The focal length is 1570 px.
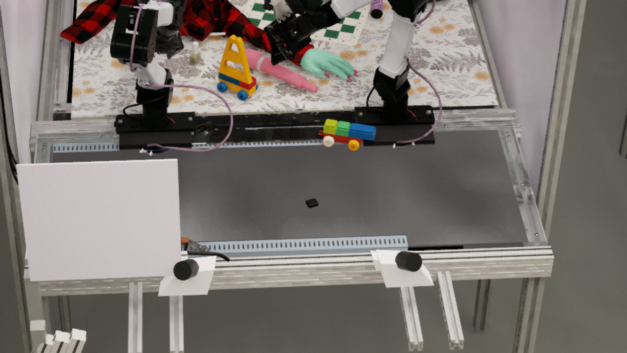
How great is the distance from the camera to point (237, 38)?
157.85 inches

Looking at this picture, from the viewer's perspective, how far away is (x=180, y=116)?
3996mm

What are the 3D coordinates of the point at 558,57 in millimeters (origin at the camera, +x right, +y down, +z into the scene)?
(569, -276, 3652)

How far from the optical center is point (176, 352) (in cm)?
340.1

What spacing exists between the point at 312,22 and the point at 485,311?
41.49 inches

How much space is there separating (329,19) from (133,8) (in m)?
0.513

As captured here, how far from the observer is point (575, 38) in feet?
11.783

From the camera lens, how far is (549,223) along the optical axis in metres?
3.948

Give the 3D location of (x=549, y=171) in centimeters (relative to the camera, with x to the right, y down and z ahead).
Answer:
(57.8, -1.3, 385.3)

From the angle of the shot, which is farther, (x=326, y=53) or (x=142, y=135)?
(x=326, y=53)

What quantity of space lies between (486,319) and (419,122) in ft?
2.522

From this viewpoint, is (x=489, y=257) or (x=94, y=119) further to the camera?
(x=94, y=119)

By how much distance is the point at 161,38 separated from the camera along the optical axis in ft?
13.117

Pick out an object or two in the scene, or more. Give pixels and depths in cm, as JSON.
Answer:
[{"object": "colourful toy block vehicle", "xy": [233, 77], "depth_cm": 408.5}, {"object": "toy cart", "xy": [350, 138], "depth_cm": 392.9}, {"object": "pink rod", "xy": [256, 62], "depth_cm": 417.5}]

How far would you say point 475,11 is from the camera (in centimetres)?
450.7

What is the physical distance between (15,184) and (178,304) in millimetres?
539

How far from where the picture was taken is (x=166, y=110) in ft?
12.952

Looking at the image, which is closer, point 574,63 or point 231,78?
point 574,63
